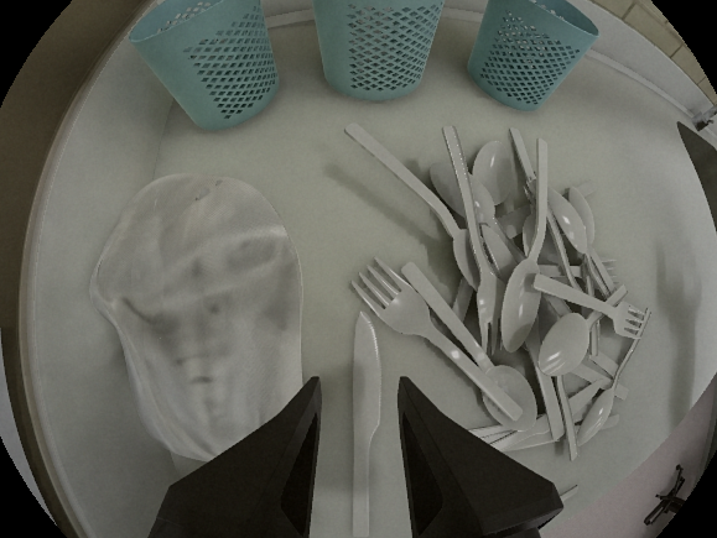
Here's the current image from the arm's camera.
> Camera distance of the point at 390,534?
12.7 cm
> Camera-to-white knife at 367,362 range?
15.0 cm
> Any idea how far the point at 518,355 is from the white knife at 367,362?
10.0 cm
> Measure the straight-line distance from the blue mesh cup at 410,17 to the point at 450,29.
18.6 cm
> Distance of the point at 384,475 from the lens?
13.8 cm
